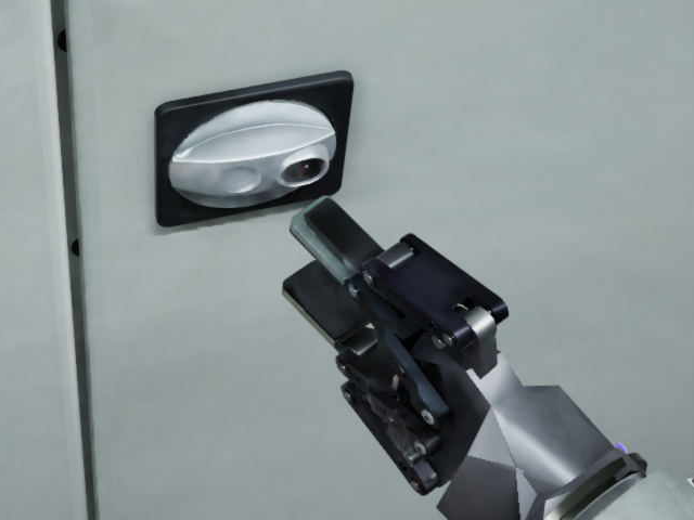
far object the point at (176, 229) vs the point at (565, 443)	The point at (176, 229)
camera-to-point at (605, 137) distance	95.4 centimeters
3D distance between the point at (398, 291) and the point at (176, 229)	17.4 centimeters
